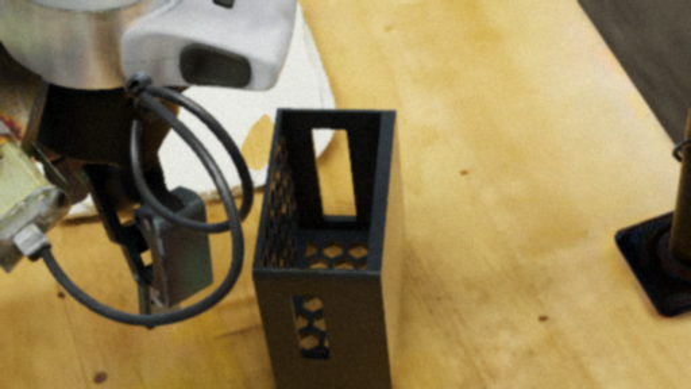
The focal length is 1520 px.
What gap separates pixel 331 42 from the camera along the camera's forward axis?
1.211 meters

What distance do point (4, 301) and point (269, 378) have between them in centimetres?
20.4

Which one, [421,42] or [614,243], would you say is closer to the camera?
[614,243]

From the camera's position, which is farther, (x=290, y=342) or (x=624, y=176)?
(x=624, y=176)

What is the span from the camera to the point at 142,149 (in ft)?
2.298

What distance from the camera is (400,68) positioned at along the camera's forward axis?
1188 millimetres

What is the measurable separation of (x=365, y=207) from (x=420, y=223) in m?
0.052

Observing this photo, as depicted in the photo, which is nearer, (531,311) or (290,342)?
(290,342)

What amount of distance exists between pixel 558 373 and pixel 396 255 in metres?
0.132

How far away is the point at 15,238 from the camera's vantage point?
1.989 ft

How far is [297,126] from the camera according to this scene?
0.998 metres

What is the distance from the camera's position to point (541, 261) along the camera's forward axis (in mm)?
1064

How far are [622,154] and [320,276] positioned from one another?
1.028 feet

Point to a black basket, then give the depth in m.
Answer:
(286, 200), 1.017 m

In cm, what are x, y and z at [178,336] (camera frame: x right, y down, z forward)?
(-11.5, 9.8, 104.7)

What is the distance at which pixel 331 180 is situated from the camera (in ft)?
3.684

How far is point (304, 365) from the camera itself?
3.235ft

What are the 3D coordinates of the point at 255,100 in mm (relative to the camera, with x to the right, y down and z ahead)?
(-69, -72, 1175)
